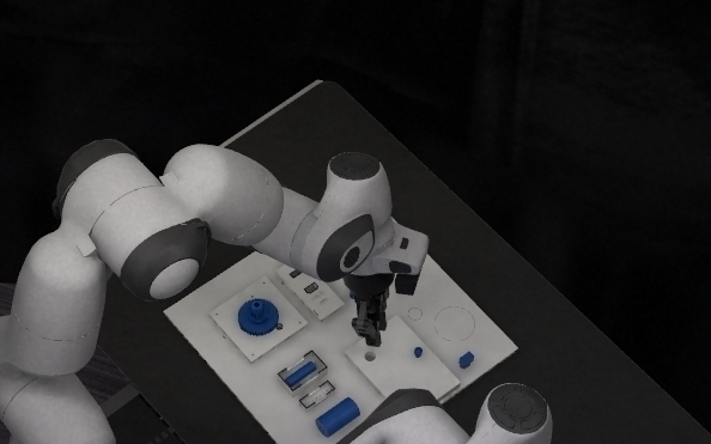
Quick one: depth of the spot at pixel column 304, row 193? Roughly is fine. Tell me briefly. Approximately 10 ft.
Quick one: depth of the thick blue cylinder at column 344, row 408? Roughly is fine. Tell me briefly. Approximately 10 ft.
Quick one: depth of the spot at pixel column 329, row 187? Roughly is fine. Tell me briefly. Approximately 9 ft.
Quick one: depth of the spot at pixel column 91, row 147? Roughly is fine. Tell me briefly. Approximately 8 ft.
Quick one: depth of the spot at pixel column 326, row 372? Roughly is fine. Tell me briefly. Approximately 10 ft.
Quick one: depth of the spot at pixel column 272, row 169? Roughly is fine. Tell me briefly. Approximately 10 ft.
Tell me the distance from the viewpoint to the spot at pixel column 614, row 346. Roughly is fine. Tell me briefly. That's 10 ft.
